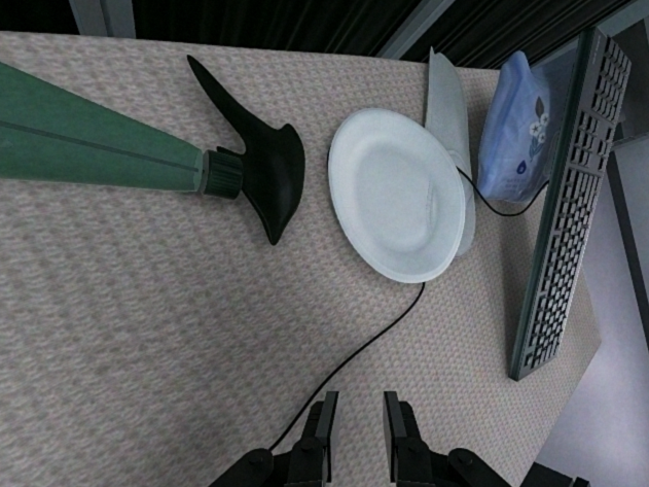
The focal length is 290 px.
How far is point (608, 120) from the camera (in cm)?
38.0
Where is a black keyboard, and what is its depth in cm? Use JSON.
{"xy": [567, 196], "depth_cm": 35.4}
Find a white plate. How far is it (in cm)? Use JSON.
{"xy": [366, 151], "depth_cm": 30.0}
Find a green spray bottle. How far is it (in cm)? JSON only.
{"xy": [80, 132], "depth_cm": 14.7}
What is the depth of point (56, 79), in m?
0.177
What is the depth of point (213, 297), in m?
0.217
